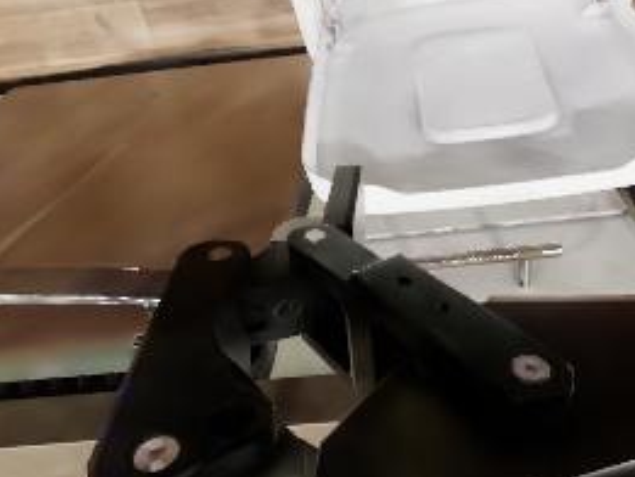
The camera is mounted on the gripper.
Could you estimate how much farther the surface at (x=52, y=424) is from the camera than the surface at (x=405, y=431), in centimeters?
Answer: 29.6
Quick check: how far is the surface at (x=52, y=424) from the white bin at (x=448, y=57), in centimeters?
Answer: 40.0
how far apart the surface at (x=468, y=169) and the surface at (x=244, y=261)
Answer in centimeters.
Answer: 28.0
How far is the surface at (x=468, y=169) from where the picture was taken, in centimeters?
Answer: 36.2
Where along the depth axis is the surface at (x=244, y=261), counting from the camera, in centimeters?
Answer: 11.2
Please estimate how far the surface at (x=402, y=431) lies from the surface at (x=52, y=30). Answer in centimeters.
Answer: 127.4
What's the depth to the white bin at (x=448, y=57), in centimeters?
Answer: 47.1
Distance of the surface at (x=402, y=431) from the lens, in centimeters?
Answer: 7.5
